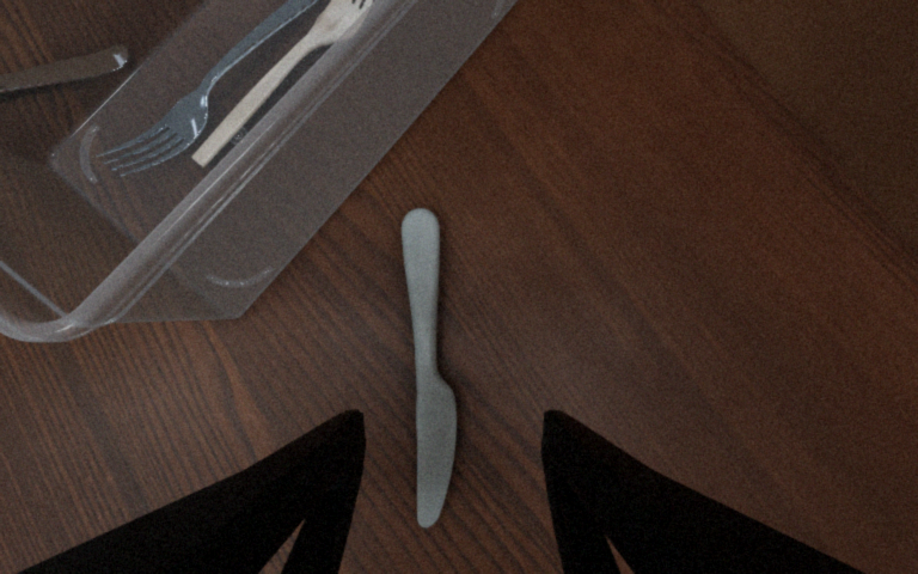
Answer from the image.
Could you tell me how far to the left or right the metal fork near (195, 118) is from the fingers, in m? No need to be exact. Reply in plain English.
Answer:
To line the gripper up with the metal fork near (195, 118), it needs to move 0.16 m to the left.
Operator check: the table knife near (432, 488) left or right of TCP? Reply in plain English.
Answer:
The lateral correction needed for the table knife near (432, 488) is to the left.
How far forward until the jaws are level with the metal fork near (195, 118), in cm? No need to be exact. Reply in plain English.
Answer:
Projected onto the approach axis, the distance from the fingertips to the metal fork near (195, 118) comes to 16 cm.
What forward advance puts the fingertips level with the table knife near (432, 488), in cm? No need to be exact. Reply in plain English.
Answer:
The fingertips would come level with the table knife near (432, 488) after a forward move of 7 cm.
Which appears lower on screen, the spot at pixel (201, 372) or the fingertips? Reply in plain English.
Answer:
In the photo, the fingertips appear lower than the spot at pixel (201, 372).
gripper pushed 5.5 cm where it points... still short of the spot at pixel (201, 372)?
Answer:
Yes
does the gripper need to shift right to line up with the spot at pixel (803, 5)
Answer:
Yes
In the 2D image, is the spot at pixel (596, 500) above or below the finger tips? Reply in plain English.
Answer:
In the 2D image, the spot at pixel (596, 500) is below the finger tips.
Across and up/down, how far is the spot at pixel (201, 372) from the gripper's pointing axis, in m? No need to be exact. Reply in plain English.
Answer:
The in-plane displacement from the gripper axis to the spot at pixel (201, 372) amounts to 0.14 m to the left and 0.04 m down.
